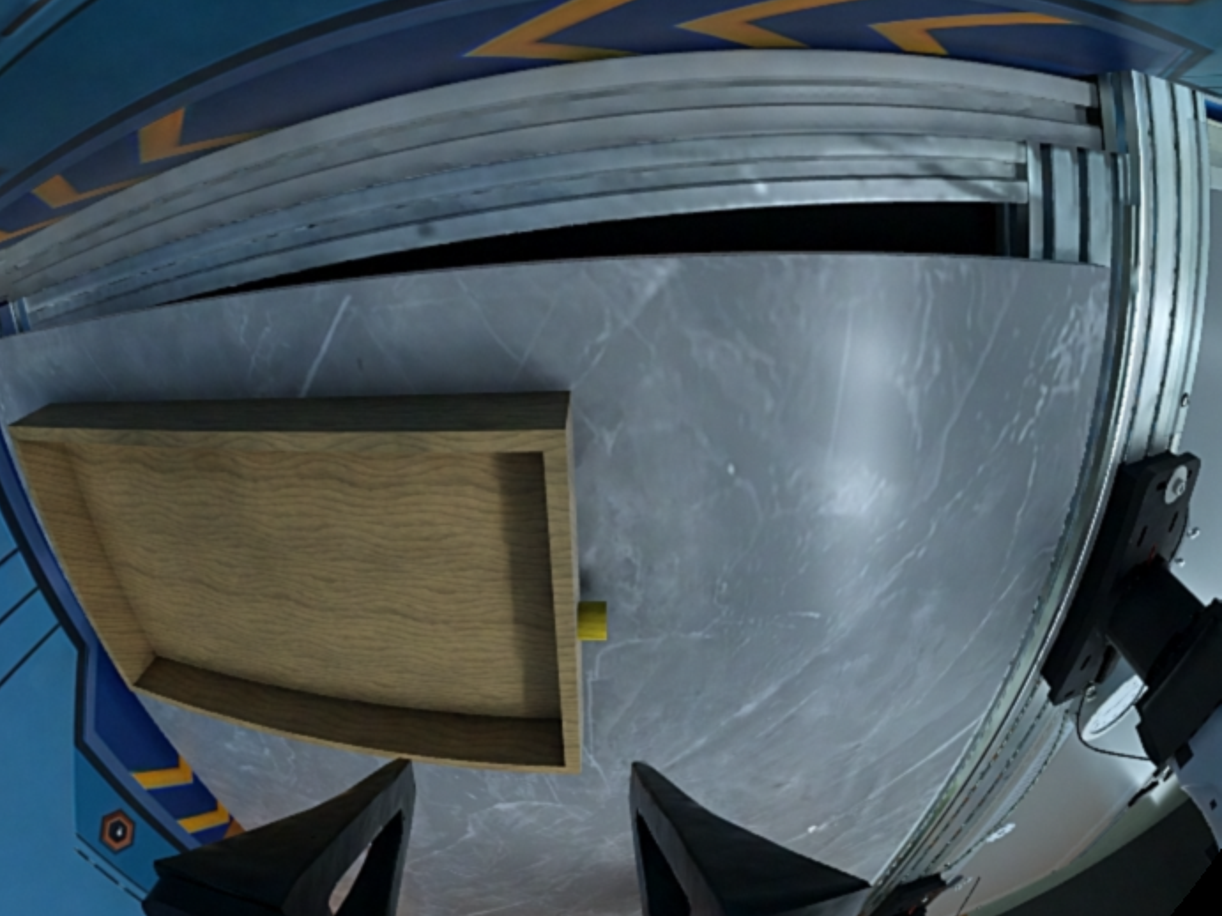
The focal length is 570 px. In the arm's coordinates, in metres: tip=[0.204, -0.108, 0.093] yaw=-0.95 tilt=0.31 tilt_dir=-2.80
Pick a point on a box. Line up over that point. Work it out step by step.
Box: pixel (465, 503)
Spot straight below the gripper: (556, 519)
Offset right in the picture ≈ -0.040 m
Offset up in the picture ≈ 0.005 m
Picture right, in the arm's axes = (cos(yaw), sin(yaw)) = (cos(-0.95), sin(-0.95)) = (0.582, -0.813)
Picture up, in the arm's axes = (-sin(yaw), cos(yaw)) = (0.813, 0.582)
Move = offset right * picture right + offset up * picture up = -0.040 * (0.582, -0.813) + 0.005 * (0.813, 0.582) = (-0.019, 0.035) m
New position = tip + move = (0.204, -0.108) + (-0.019, 0.035) = (0.185, -0.073) m
Distance to move = sqrt((-0.019)^2 + 0.035^2) = 0.040 m
Lined up before moving (within 0.02 m)? 0.040 >= 0.02, so no
